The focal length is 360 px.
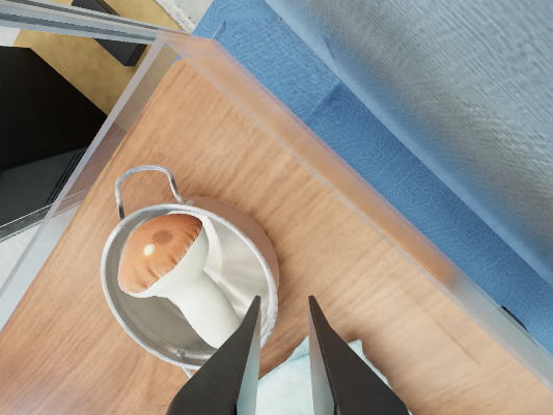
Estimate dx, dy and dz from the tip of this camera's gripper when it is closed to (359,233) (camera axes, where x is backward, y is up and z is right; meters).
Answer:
(-0.012, 0.035, 0.040)

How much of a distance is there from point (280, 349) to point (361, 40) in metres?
0.196

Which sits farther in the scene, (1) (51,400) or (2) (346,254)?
(1) (51,400)

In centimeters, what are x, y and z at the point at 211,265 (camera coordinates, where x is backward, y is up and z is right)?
(-21.7, -3.4, -3.9)

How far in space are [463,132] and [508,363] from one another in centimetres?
13.3

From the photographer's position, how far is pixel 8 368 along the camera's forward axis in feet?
0.967

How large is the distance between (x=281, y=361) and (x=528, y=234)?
0.216 meters

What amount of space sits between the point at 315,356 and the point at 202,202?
3.67 inches

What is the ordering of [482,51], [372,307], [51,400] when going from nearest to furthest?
[482,51] < [372,307] < [51,400]

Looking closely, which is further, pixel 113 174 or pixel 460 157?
pixel 460 157

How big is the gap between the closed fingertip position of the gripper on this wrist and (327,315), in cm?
4.5

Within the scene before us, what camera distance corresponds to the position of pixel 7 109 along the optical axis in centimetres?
58.7

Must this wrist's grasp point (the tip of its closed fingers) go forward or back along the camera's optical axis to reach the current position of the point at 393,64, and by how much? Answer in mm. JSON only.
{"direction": "forward", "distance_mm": 26}

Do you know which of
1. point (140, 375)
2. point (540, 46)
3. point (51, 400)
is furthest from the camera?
point (51, 400)

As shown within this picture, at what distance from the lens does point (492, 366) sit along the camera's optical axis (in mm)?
204

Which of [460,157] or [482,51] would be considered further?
[460,157]

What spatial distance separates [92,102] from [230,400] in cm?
80.1

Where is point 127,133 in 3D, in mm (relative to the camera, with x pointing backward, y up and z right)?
(-202, 41, -82)

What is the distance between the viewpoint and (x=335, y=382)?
120 millimetres

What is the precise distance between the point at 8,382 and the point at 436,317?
33.2 cm

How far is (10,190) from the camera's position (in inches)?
21.98

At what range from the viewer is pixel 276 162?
7.42 inches

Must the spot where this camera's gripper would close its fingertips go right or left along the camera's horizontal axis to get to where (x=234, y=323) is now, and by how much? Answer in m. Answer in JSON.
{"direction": "left", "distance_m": 0.027}

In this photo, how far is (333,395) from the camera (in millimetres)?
115

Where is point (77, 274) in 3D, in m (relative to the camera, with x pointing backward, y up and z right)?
(-0.244, -0.044, -0.132)

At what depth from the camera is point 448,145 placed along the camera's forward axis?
25.3 cm

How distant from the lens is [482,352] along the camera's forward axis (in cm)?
20.2
